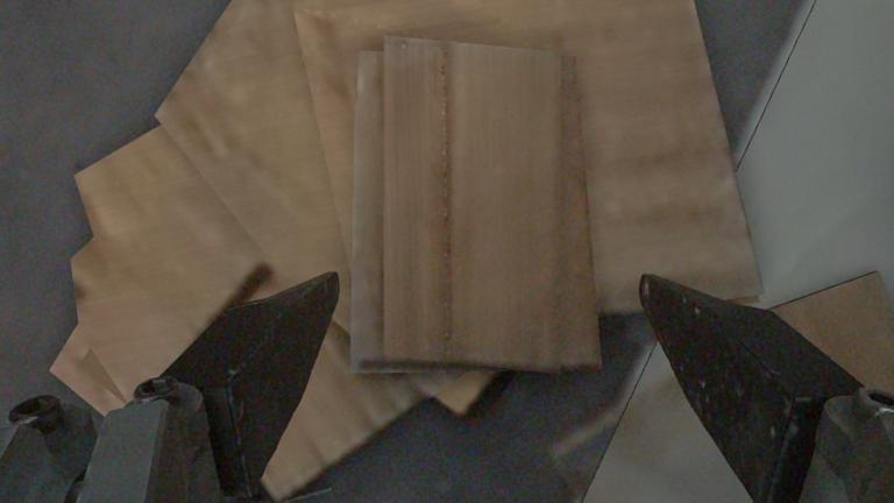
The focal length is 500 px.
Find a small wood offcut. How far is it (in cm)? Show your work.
Position in the image: (492, 106)
Edges: (472, 44), (472, 364)
Size in the image = 364 - 44 = 320 px
Actual size ~ 11.4 cm
Distance from the camera = focal length * actual size / size in the image = 500 * 11.4 / 320 = 17.8 cm
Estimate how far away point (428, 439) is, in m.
0.201
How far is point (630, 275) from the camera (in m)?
0.181
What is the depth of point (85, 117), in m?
0.203
